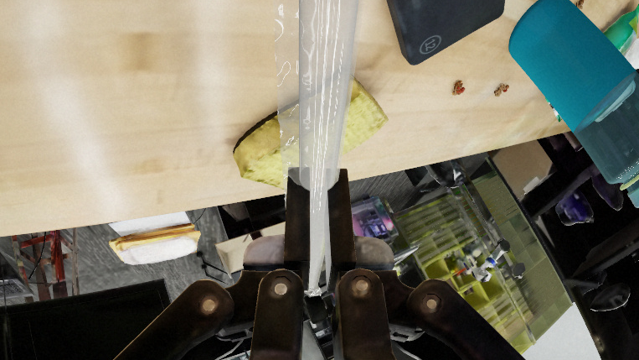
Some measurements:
### How far ahead along the tool axis is the blue water bottle at pixel (628,126) from the TCP? Round it.
3 inches

### aim check on the black flat case at pixel (430,0), tolerance 1.6 inches
(Y/N)
N

### Forward distance along the gripper's pointing direction, fingertips to the black flat case at pixel (430,0)? Round it.
5 inches

### left or right of the gripper, the blue water bottle at pixel (628,126)?
right

